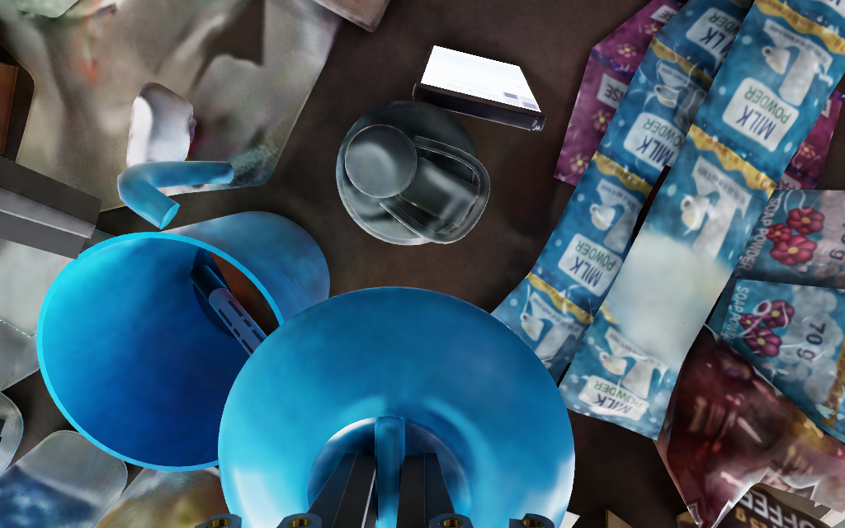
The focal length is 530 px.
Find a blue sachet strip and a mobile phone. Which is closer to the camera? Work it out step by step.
Blue sachet strip: pixel (677, 272), depth ≈ 36.6 cm
Mobile phone: pixel (448, 77), depth ≈ 31.1 cm
Compare the depths: 31.1 < 36.6
Closer: mobile phone
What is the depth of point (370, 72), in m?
0.416
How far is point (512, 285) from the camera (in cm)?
45.2
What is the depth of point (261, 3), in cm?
40.3
